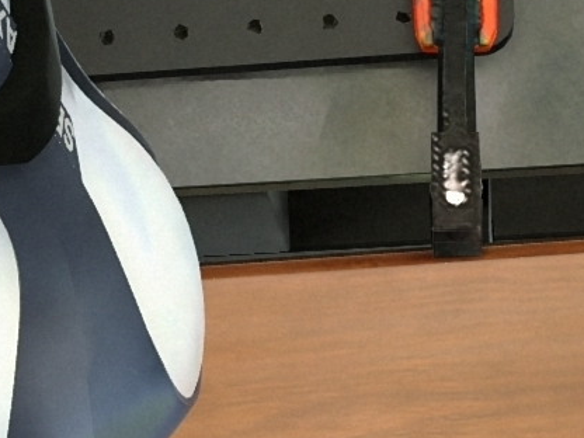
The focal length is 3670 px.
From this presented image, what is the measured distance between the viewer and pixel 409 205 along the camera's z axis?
1930mm

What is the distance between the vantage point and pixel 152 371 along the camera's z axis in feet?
2.785

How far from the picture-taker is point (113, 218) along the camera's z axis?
33.00 inches

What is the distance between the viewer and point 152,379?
2.789 feet

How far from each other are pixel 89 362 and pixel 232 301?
0.397 meters

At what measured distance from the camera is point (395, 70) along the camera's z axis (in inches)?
49.66

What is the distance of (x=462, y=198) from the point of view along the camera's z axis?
1.207 m

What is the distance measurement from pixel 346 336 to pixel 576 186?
71.5cm

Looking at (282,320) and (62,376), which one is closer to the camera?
(62,376)

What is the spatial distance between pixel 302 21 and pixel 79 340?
43.6cm

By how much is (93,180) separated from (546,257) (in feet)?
1.362

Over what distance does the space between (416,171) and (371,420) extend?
9.1cm

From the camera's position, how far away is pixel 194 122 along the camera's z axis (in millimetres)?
1262

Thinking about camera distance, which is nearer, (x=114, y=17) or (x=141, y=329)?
(x=141, y=329)

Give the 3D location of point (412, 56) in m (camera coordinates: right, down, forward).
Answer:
(0.041, -0.055, 1.255)

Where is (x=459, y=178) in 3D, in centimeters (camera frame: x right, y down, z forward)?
(5.5, -1.3, 120.8)

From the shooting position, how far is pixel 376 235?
1929 mm

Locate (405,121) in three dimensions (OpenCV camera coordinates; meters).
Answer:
(0.039, -0.033, 1.258)

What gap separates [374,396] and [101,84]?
14.7 centimetres

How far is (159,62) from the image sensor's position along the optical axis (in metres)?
1.254
